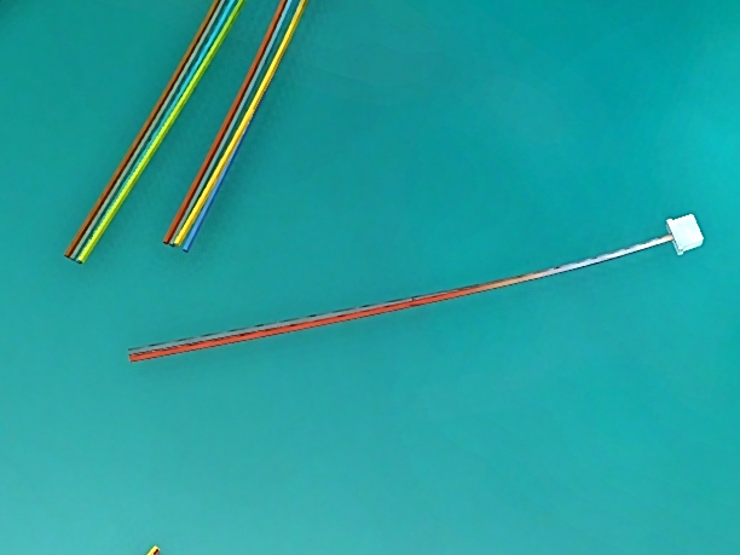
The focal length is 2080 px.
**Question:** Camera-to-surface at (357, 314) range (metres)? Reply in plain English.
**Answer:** The camera is 0.336 m from the surface at (357, 314).

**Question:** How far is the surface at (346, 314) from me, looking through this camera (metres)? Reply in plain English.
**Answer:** About 0.337 m from the camera.

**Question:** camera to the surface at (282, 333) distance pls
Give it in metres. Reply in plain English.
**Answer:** I'd estimate 0.337 m.

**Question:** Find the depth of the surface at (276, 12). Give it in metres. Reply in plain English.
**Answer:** Its depth is about 0.357 m.

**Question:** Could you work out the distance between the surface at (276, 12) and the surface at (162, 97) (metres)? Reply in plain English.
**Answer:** About 0.024 m apart.

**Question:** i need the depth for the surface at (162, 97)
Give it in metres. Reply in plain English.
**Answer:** The camera is 0.353 m from the surface at (162, 97).

